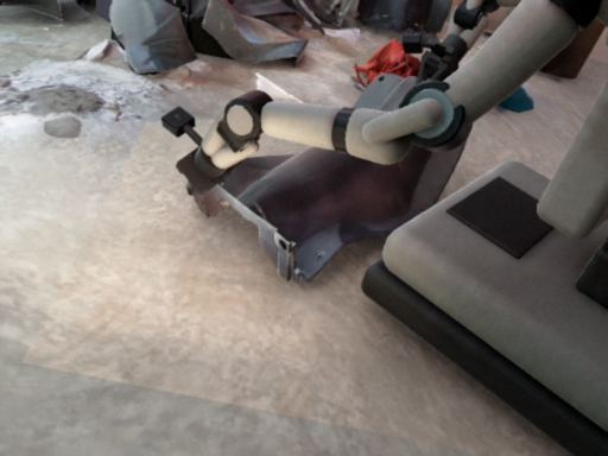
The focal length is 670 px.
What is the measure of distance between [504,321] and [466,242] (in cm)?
15.8

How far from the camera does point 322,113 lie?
0.935 metres

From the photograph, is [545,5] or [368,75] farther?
[368,75]

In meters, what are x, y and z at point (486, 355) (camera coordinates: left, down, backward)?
(-0.286, 0.200, -1.052)

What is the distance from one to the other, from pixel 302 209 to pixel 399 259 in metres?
0.228

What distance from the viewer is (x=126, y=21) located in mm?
1693

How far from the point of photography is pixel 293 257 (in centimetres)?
112.2

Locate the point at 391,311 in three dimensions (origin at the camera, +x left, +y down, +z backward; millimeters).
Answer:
(-149, 143, -1143)

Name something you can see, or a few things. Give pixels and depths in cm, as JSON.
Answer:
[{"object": "small angular fragment", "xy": [106, 48], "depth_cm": 168.0}]

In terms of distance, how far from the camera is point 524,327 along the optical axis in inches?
39.41

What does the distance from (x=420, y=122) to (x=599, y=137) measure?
12.00 inches

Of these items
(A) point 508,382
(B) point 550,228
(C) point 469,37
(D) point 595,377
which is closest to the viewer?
(D) point 595,377

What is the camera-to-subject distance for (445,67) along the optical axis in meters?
1.402

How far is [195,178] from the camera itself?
3.683 feet

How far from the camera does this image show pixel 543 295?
1054 mm

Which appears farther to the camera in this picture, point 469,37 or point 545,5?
point 469,37

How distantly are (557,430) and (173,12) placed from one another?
1331 millimetres

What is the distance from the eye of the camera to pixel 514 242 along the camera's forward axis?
113.5cm
